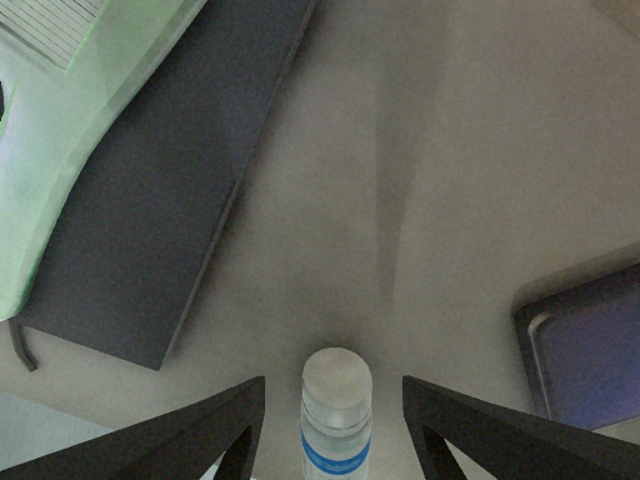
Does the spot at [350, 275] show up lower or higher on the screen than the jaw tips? In the picture, the spot at [350, 275] appears higher than the jaw tips.
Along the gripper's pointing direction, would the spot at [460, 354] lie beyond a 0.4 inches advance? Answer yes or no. yes
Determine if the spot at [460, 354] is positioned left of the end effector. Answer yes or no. no
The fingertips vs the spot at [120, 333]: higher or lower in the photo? The fingertips are lower in the photo.
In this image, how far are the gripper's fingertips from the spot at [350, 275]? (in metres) The gap is 0.044 metres.
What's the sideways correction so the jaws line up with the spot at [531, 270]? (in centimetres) Best guess: 8.3 centimetres right.
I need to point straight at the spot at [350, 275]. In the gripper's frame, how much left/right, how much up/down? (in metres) Go 0.008 metres right and 0.042 metres up.
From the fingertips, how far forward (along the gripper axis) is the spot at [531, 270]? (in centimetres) Approximately 0.8 centimetres.
